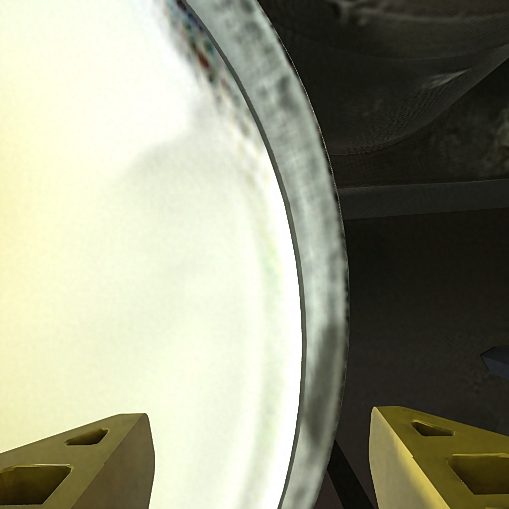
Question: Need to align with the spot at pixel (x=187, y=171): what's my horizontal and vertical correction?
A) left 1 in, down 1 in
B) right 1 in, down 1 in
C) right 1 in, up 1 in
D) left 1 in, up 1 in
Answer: D

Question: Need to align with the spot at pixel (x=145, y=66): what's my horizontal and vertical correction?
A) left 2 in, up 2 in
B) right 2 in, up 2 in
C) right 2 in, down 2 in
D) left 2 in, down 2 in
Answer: A

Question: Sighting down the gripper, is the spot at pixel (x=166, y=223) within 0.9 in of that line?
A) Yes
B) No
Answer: B

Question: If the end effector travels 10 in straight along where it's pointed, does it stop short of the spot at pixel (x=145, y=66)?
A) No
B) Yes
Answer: A

